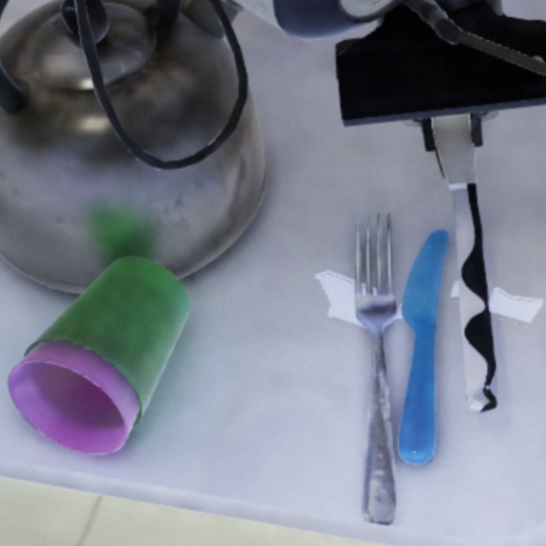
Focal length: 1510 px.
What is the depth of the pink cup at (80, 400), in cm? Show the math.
Physical size ~ 7.8 cm
Endpoints: (14, 367), (132, 426)
Apparent size = sqrt((132 - 14)**2 + (426 - 367)**2) = 132 px
Depth = focal length * physical size / apparent size = 1510 * 7.8 / 132 = 89.2 cm
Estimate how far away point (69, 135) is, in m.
0.902
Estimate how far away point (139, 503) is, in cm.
67.5
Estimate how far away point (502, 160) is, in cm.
105.0
